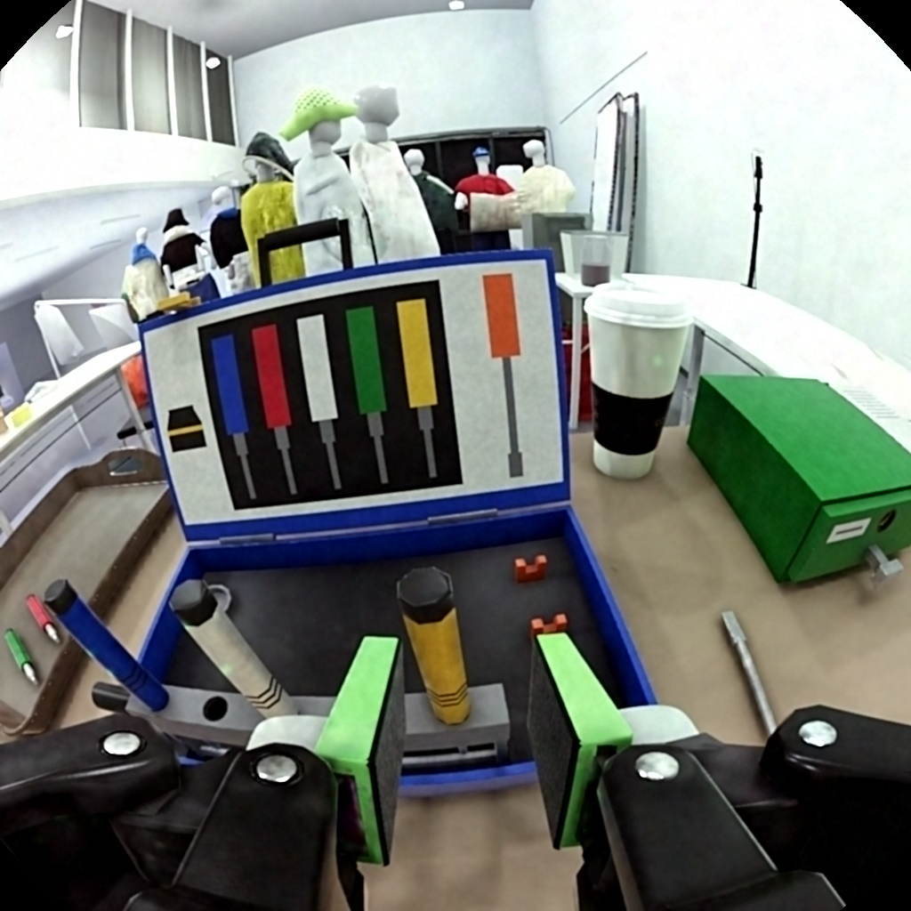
[request] Is the gap between the fingertips and the white coffee cup at pixel (625, 420) smaller than 60 cm?
[reply] Yes
[request] Distance from the end of the fingers to the white screwdriver at pixel (199, 609), please. I need it in centimeters. No need to be exact.
[reply] 7 cm
[request] From the wrist camera view, is the spot at pixel (338, 575) on the gripper's left side?
[reply] Yes
[request] fingers to the blue screwdriver at pixel (71, 613) how far
I need it in centimeters. No need to be exact.
[reply] 14 cm
